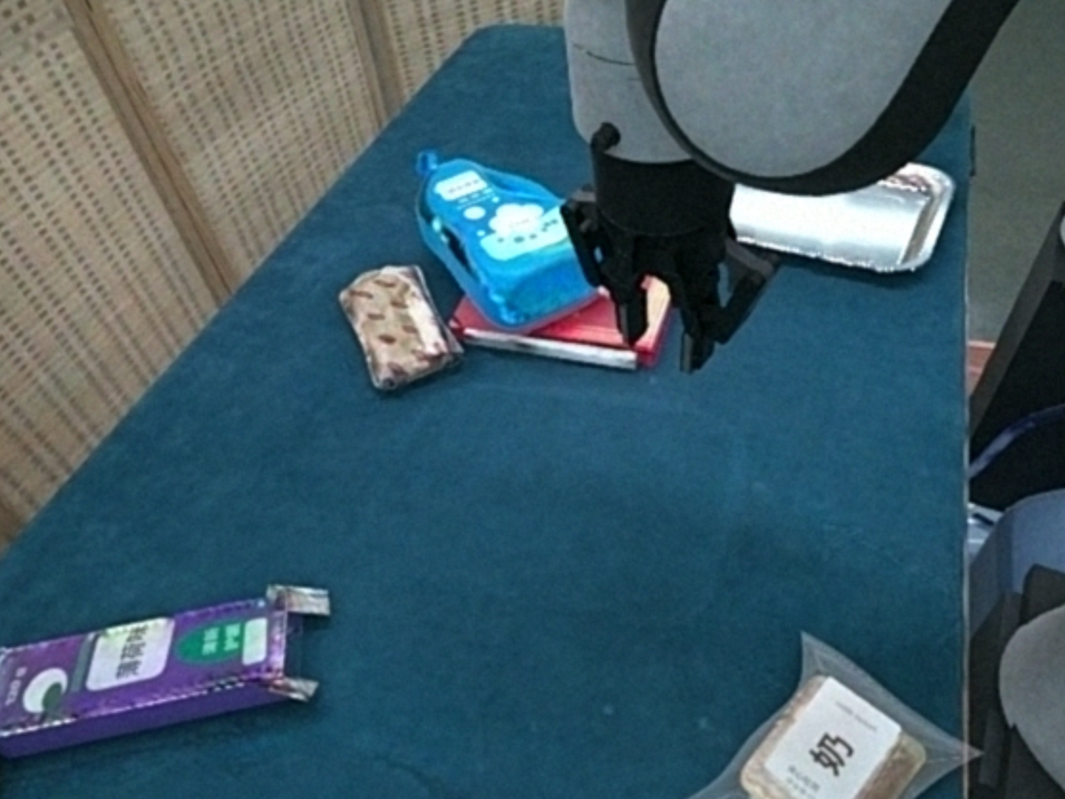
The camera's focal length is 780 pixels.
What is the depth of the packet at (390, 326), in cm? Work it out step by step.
Physical size ≈ 7.7 cm
Endpoints: (360, 339), (434, 308)
Size in pixels = √((434 - 360)² + (339 - 308)²) = 80 px
Distance = focal length · physical size / size in pixels = 780 · 7.7 / 80 = 75.1 cm
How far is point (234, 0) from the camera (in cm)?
111.4
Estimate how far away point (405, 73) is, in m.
1.425
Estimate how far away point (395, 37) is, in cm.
137.6
